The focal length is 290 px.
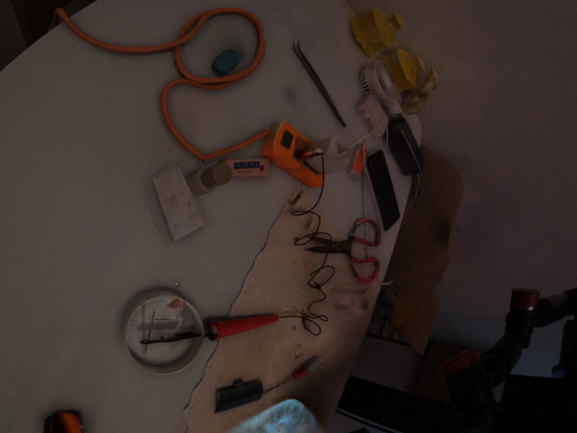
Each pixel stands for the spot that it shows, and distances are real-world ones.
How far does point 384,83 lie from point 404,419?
1.02 meters

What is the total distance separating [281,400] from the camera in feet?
1.23

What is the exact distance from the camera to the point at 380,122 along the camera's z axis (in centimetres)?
57.1

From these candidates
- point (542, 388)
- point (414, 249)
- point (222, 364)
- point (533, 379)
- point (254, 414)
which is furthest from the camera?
point (414, 249)

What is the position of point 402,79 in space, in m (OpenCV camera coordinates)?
(0.279, -0.334, 0.616)

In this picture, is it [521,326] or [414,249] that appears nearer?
[521,326]

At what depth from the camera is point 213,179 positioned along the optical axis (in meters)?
0.27

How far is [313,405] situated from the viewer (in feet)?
1.38

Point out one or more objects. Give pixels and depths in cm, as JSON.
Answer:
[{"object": "orange cable", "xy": [252, 17], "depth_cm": 37.3}, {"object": "dark grey curved shell", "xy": [245, 397], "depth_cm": 32.3}, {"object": "orange electrical box", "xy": [286, 148], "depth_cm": 38.0}, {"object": "white hand fan", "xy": [389, 89], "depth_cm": 57.0}, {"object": "dark power bank", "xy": [403, 134], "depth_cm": 58.3}]

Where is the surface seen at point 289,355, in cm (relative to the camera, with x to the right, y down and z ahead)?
(0.1, 20.3, 39.2)

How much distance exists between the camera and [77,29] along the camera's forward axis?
21.5 cm

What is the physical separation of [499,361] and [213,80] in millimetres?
545

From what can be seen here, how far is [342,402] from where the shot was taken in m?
0.96

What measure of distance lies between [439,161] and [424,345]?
1254 mm

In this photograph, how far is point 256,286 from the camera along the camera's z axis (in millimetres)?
364

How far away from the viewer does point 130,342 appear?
0.25m

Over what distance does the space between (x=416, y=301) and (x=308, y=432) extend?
1.23 metres

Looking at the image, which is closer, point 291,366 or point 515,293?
point 291,366
